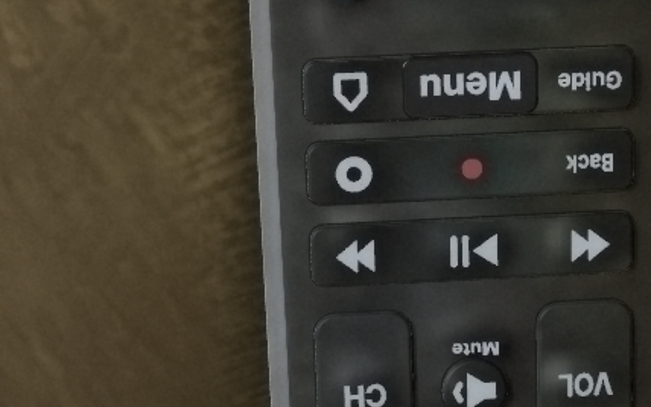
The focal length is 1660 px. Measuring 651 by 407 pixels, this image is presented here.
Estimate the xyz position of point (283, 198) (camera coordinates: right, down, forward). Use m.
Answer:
(-0.005, -0.001, 0.180)

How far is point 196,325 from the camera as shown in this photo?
20.3 cm

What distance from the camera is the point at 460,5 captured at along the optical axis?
175mm

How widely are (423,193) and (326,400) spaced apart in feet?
0.086

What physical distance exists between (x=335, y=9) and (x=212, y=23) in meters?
0.023

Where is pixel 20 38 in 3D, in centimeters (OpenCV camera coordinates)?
(-3.6, -2.0, 19.6)

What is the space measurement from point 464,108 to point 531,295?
0.023 meters

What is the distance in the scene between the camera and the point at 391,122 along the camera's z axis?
178mm

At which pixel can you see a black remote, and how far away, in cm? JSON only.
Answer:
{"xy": [505, 357], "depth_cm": 18.6}

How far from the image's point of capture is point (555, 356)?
18.5 centimetres

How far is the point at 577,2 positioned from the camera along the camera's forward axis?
17.6cm

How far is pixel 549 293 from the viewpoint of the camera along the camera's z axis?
184 mm

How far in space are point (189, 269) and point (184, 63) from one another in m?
0.025

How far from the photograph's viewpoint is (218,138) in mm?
196

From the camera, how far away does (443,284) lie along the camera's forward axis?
183mm
